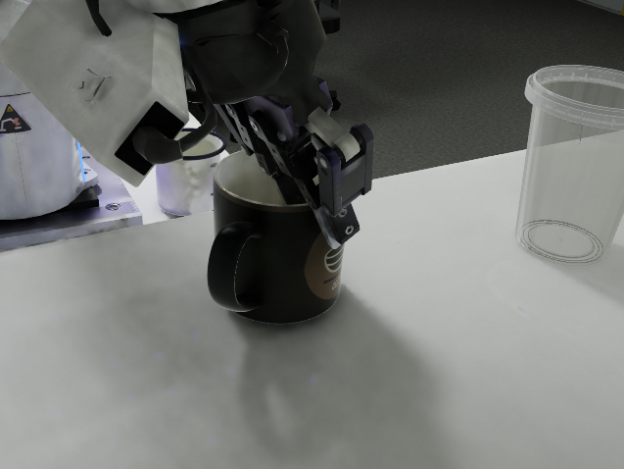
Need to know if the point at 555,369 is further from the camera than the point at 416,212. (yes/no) no
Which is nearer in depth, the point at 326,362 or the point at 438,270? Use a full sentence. Comparing the point at 326,362 with the point at 438,270, the nearer to the camera is the point at 326,362.
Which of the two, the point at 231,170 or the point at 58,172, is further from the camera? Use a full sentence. When the point at 231,170 and the point at 58,172 are compared by camera distance, the farther is the point at 58,172.
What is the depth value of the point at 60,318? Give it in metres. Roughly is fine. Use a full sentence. Seen from the camera, the point at 60,318 lies at a depth of 0.47 meters.
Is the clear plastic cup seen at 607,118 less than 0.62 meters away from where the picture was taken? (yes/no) yes
